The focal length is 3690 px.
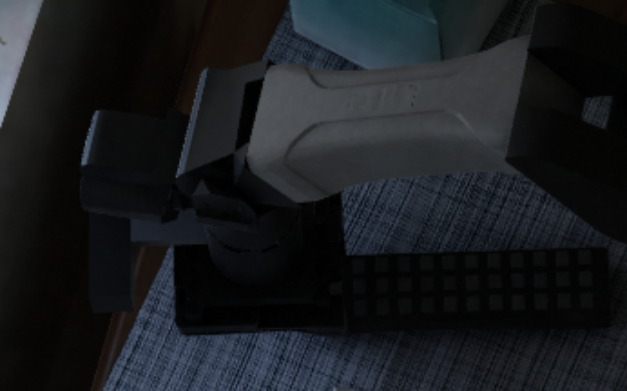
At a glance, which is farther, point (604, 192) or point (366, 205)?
point (366, 205)

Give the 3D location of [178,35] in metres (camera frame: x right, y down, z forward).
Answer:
(-0.100, -0.118, 2.725)

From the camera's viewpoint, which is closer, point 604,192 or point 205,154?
point 604,192

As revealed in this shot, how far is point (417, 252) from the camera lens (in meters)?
2.33

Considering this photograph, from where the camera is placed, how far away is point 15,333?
2.43 meters

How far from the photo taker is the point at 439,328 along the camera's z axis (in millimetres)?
2295

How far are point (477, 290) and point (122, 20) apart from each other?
1.244ft

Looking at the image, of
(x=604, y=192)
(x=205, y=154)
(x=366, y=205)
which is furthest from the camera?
(x=366, y=205)

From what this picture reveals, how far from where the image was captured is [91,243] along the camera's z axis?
7.186ft

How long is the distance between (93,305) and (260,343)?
16.0cm

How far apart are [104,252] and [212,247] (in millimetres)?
65

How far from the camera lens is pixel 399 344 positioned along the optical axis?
2.31m

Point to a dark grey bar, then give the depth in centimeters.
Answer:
(499, 292), 228.3 centimeters

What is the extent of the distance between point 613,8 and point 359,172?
0.42 m

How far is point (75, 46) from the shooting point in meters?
2.40

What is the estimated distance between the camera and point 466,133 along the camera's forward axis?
193.9 centimetres

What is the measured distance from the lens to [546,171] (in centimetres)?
190.9

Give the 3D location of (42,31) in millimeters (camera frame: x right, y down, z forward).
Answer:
(-169, -102, 2306)
